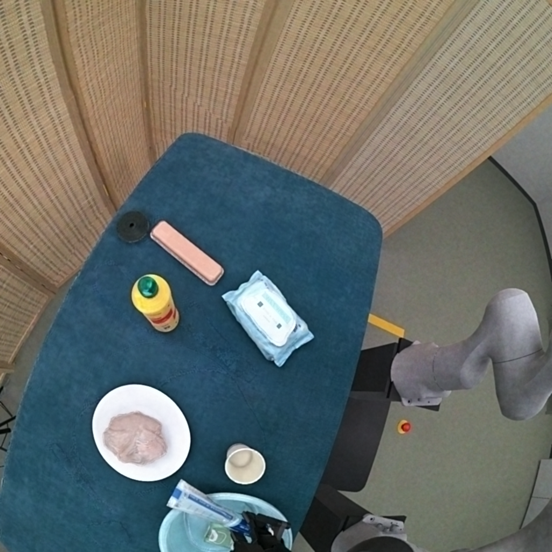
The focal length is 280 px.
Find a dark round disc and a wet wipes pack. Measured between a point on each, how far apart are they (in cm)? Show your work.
Dark round disc: at (126, 232), depth ≈ 58.2 cm
Wet wipes pack: at (261, 324), depth ≈ 54.0 cm
Offset in the image plane ≈ 38.4 cm
Depth offset = 58.2 - 54.0 = 4.2 cm
Total distance = sqrt(offset in the image plane^2 + depth offset^2) = sqrt(38.4^2 + 4.2^2) = 38.6 cm
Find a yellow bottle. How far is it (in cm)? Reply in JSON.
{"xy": [164, 316], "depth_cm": 42.7}
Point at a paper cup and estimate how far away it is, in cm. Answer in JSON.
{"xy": [253, 464], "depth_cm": 46.7}
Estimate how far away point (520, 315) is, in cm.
33.9
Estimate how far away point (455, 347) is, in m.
0.486
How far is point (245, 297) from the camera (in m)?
0.557
